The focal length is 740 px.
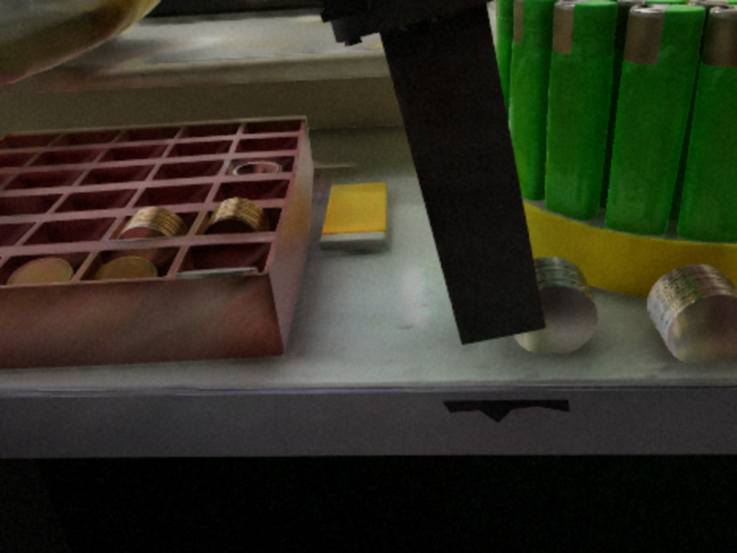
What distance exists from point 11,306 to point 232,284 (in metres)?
0.066

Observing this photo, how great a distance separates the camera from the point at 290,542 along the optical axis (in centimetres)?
86.0

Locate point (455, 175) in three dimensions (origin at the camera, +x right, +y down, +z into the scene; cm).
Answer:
(2.1, -2.4, 17.8)

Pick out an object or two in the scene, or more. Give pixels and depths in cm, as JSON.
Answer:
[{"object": "reddish-brown compartment tray", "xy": [104, 175], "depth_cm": 30.6}]

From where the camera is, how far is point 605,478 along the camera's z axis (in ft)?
2.534

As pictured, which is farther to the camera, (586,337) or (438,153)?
(586,337)

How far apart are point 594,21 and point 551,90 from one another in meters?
0.026

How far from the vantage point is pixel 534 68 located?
0.242 metres

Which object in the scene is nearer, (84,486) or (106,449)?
(106,449)

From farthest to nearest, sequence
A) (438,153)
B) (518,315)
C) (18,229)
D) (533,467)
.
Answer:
1. (533,467)
2. (18,229)
3. (518,315)
4. (438,153)

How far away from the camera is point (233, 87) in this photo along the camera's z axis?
41.9 cm

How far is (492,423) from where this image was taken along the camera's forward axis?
20.9 cm

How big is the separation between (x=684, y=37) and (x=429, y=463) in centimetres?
63.9

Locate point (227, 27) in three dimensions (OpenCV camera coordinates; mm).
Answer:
(-75, -132, 400)

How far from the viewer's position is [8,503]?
287mm

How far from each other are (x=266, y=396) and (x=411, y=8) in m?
0.115

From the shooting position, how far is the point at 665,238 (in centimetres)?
23.0

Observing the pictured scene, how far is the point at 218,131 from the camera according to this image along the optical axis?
13.79 inches
